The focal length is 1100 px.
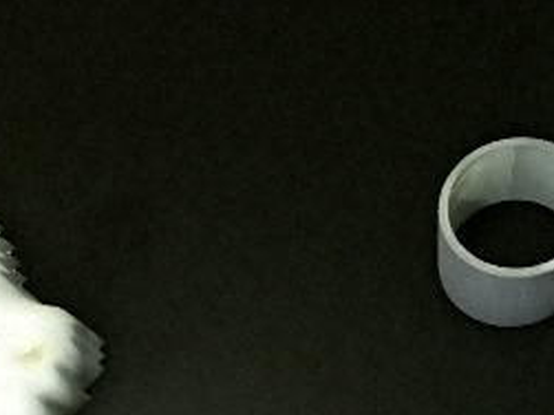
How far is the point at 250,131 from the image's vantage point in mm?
702

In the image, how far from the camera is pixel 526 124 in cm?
66.9

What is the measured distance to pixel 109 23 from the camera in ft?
2.546

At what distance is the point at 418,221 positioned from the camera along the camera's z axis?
25.29 inches

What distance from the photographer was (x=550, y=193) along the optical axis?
0.620 metres

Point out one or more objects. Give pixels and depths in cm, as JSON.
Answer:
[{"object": "tape roll", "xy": [484, 294], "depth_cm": 57.3}]

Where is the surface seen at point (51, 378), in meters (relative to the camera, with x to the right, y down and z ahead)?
(-0.118, 0.090, 0.587)

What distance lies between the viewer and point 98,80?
747 millimetres

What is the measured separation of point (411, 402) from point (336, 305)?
0.242 ft

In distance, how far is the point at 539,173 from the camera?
612mm

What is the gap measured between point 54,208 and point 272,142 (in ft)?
0.462

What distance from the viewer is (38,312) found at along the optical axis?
1.953 ft

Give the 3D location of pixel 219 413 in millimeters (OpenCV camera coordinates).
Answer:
(-30, 111, 595)
